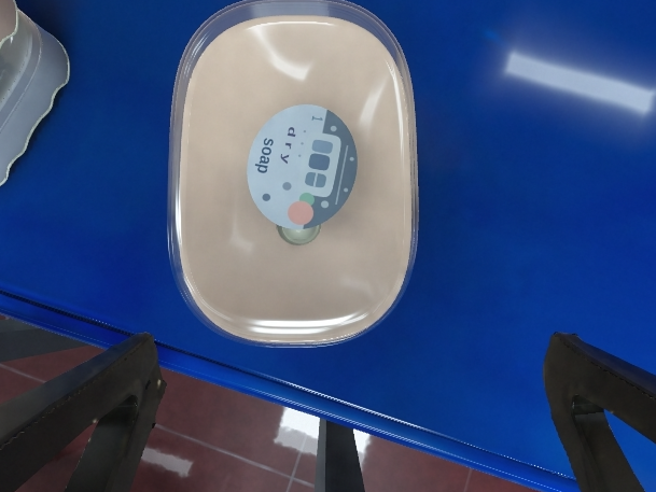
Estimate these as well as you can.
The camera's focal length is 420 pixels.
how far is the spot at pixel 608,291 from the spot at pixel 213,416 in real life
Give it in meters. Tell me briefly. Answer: approx 0.955 m
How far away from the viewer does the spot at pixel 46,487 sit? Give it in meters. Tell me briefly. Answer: About 1.010 m from the camera.
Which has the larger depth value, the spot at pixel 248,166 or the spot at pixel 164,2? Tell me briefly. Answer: It's the spot at pixel 164,2.
